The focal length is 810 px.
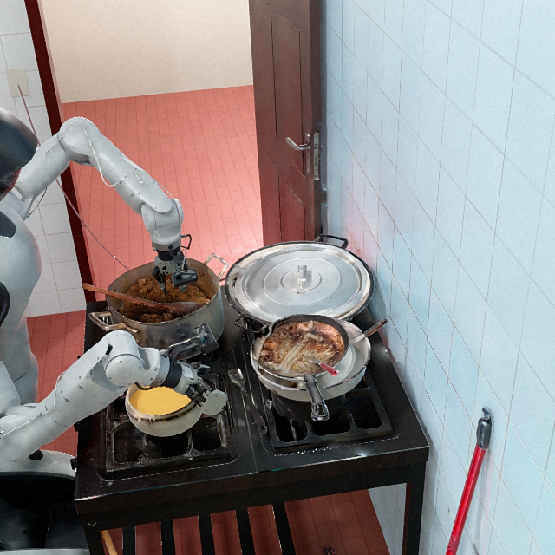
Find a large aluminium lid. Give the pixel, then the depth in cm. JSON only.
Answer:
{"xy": [271, 299], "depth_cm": 232.5}

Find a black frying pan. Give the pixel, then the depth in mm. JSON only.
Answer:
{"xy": [316, 331], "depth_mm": 2110}

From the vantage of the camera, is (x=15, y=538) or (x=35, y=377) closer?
(x=35, y=377)

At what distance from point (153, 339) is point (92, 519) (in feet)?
1.635

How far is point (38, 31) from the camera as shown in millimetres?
3233

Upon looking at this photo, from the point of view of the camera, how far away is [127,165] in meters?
2.199

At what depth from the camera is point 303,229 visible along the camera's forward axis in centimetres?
316.1

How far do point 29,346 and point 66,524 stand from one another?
73.6 cm

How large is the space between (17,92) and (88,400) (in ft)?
6.761

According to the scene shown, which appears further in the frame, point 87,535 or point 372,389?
point 372,389

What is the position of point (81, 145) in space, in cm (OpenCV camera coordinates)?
(-52.9, -35.6, 218.9)

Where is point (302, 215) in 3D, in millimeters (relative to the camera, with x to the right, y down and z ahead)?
(95, -239, 3135)

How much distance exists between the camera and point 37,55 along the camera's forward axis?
10.763ft

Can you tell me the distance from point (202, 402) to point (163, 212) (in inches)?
24.98

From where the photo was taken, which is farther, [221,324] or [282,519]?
[282,519]

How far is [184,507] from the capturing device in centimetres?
195.7

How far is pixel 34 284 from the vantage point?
6.460 ft

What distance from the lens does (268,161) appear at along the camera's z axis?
11.441 feet

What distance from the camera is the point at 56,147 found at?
86.30 inches

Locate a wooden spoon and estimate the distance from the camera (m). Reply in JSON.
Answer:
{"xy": [175, 309], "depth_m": 2.285}
